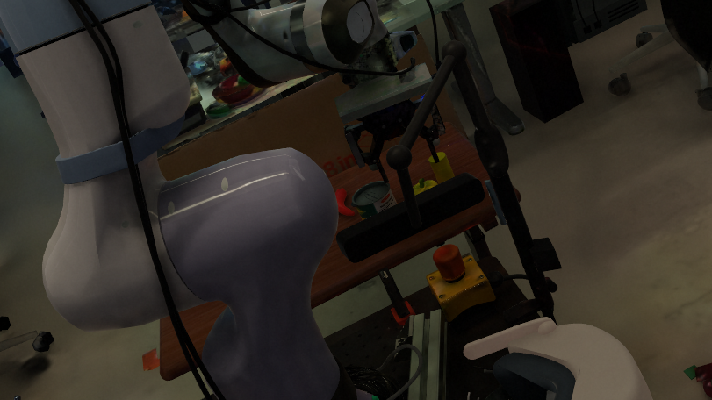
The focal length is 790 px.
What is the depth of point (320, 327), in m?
2.408
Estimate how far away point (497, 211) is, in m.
0.989
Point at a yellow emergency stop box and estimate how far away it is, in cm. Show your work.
Pixel: (463, 287)
Edge pixels: (444, 244), (486, 318)
Size in the image = sqrt((486 - 444)^2 + (318 - 244)^2) = 85 px
Physical size: about 11.6 cm
Distance = focal length * physical size / size in the image = 790 * 11.6 / 85 = 107.8 cm
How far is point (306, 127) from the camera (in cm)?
149.2
